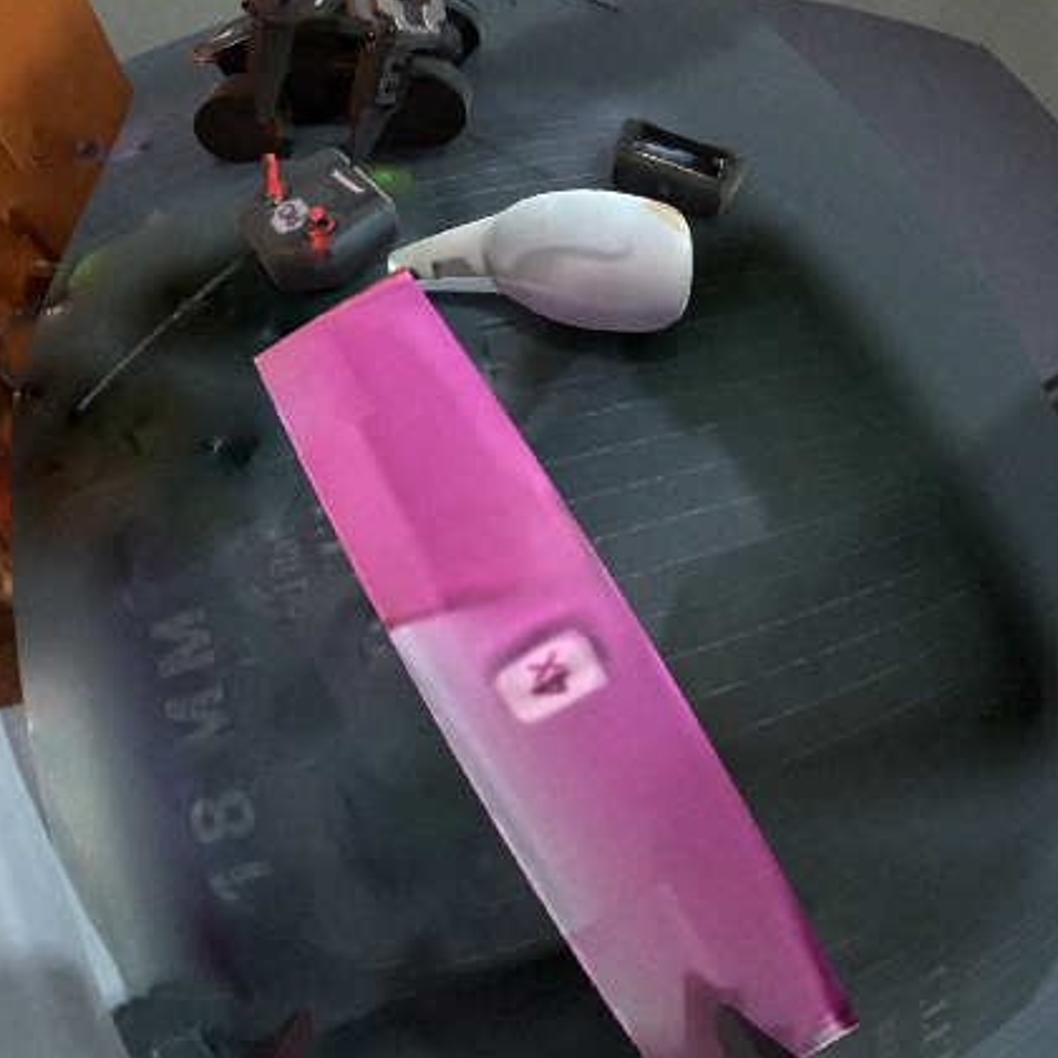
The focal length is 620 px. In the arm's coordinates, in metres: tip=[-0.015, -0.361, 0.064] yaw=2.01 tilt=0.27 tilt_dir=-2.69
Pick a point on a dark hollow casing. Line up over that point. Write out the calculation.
Dark hollow casing: pixel (643, 172)
Going straight down, the gripper lands at: (505, 856)
Error right in the picture: about 0.082 m
Error up in the picture: about 0.357 m
Picture right, in the arm's axes = (cos(yaw), sin(yaw)) = (cos(2.01), sin(2.01)) = (-0.425, 0.905)
Picture up, in the arm's axes = (-sin(yaw), cos(yaw)) = (-0.905, -0.425)
Move = error right * picture right + error up * picture up = 0.082 * (-0.425, 0.905) + 0.357 * (-0.905, -0.425) = (-0.358, -0.078) m
New position = tip + move = (-0.015, -0.361) + (-0.358, -0.078) = (-0.373, -0.439) m
Distance to move = sqrt((-0.358)^2 + (-0.078)^2) = 0.366 m
Lined up already (within 0.02 m)? 0.366 >= 0.02, so no
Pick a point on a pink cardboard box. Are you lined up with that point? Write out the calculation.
Pink cardboard box: pixel (464, 482)
Going straight down, the gripper lands at: (505, 856)
Error right in the picture: about -0.011 m
Error up in the picture: about 0.117 m
Picture right, in the arm's axes = (cos(yaw), sin(yaw)) = (cos(2.01), sin(2.01)) = (-0.425, 0.905)
Picture up, in the arm's axes = (-sin(yaw), cos(yaw)) = (-0.905, -0.425)
Move = error right * picture right + error up * picture up = -0.011 * (-0.425, 0.905) + 0.117 * (-0.905, -0.425) = (-0.101, -0.060) m
New position = tip + move = (-0.015, -0.361) + (-0.101, -0.060) = (-0.116, -0.421) m
Distance to move = sqrt((-0.101)^2 + (-0.060)^2) = 0.117 m
Lined up (within 0.02 m)? 0.117 >= 0.02, so no
